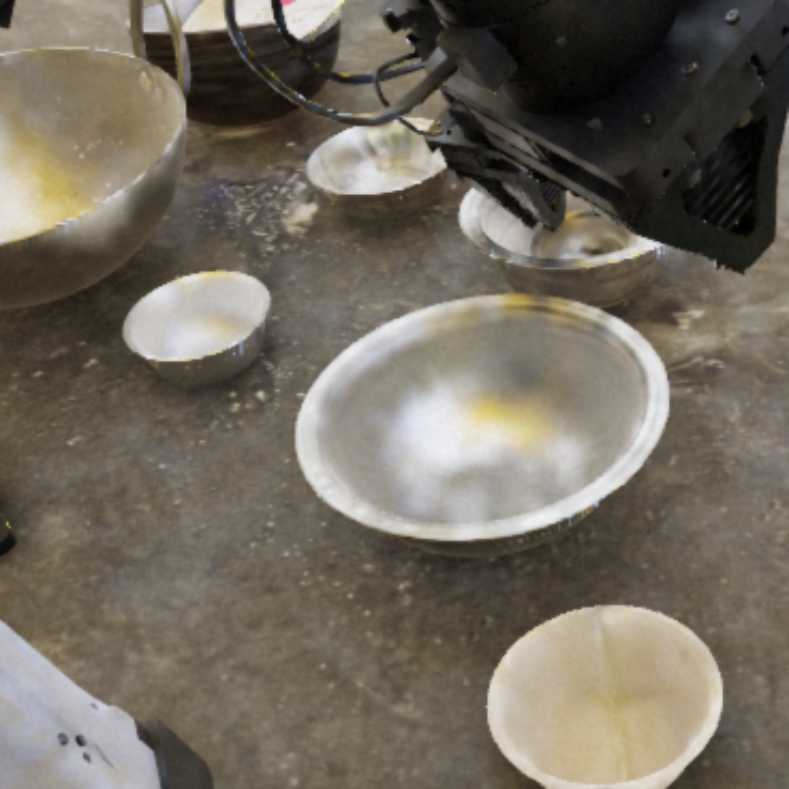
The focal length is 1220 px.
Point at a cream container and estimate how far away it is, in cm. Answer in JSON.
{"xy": [561, 721], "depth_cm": 64.2}
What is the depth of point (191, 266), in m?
1.016
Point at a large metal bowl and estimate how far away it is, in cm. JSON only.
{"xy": [60, 195], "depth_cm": 107.0}
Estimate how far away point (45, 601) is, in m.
0.763
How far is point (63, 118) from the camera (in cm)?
106.3
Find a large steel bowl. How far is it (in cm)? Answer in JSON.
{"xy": [467, 467], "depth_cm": 79.1}
